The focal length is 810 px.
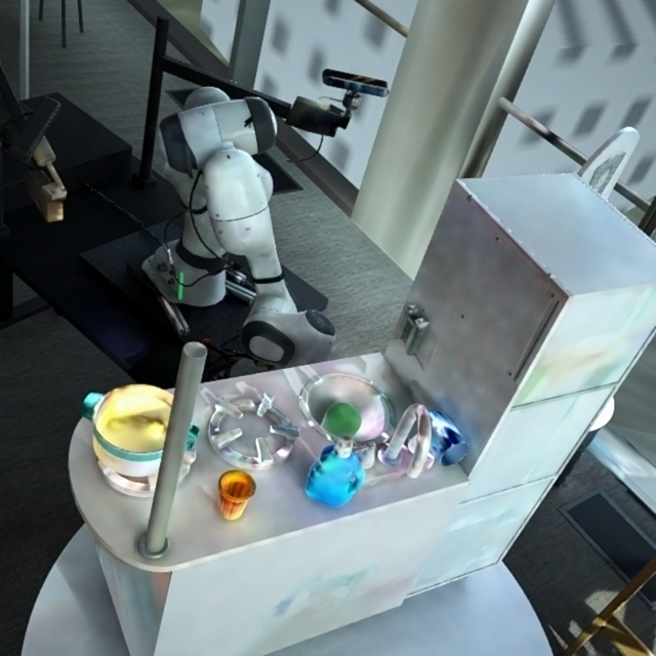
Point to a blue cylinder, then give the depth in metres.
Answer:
[452, 452], 1.297 metres

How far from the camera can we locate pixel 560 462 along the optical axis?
1.44 metres

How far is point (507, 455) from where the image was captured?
1.32 meters

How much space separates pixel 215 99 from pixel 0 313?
1569 millimetres

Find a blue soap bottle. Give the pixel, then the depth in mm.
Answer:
(338,485), 1140 mm

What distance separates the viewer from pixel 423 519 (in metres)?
1.30

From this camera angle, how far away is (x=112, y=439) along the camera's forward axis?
3.723 ft

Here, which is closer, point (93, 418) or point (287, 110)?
point (93, 418)

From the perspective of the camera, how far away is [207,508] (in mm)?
1122

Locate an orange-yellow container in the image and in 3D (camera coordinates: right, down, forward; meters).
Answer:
(234, 489), at (-0.131, 0.226, 1.128)

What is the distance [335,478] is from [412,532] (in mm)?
260

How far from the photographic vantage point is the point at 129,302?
200.4 centimetres

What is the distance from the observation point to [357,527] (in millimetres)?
1213

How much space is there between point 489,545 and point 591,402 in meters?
0.40

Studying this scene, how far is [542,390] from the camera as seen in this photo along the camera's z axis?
121.1cm

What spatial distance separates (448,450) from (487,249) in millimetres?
338

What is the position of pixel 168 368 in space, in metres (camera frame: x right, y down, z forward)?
(-0.370, 0.094, 1.873)

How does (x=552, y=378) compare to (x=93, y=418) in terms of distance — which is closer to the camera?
(x=93, y=418)

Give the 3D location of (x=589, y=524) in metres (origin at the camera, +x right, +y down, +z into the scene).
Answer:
(0.940, 0.704, 2.893)

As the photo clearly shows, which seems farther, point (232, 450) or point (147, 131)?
point (147, 131)
